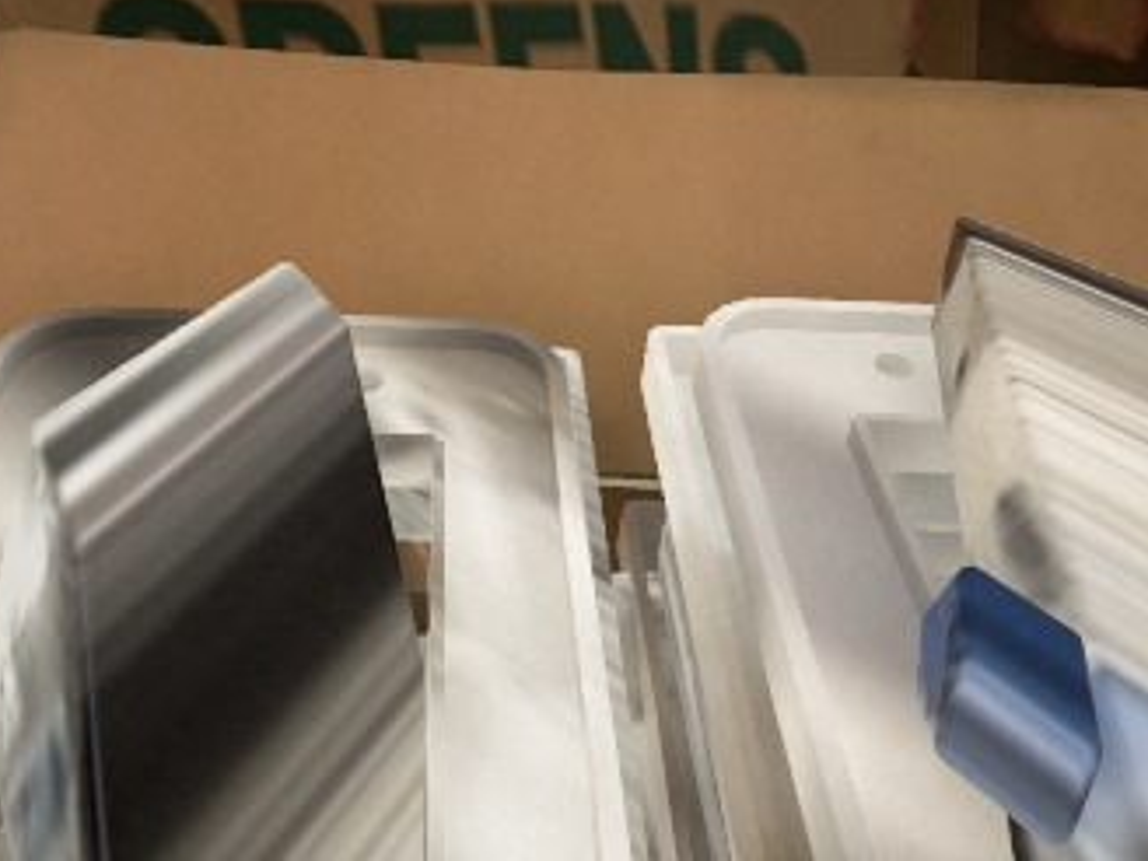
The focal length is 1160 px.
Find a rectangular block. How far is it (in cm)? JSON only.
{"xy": [152, 638], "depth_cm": 7.4}
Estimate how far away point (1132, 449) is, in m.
0.091
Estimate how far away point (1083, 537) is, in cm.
8.4
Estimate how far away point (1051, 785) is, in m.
0.068
